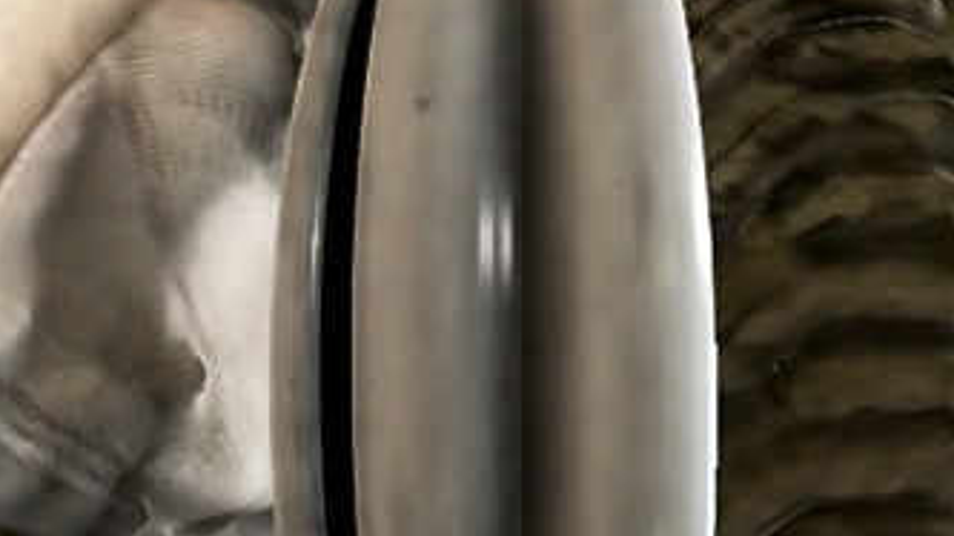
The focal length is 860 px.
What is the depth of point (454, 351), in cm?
11.8
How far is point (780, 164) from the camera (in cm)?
47.9
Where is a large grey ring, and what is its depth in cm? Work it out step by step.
Location: (528, 153)
Edge pixels: (269, 395), (713, 395)
Span in the image = 713 - 269 = 444 px
True span ≈ 6.6 cm
Distance = focal length * true span / span in the image = 860 * 6.6 / 444 = 12.8 cm
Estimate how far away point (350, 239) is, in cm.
15.2
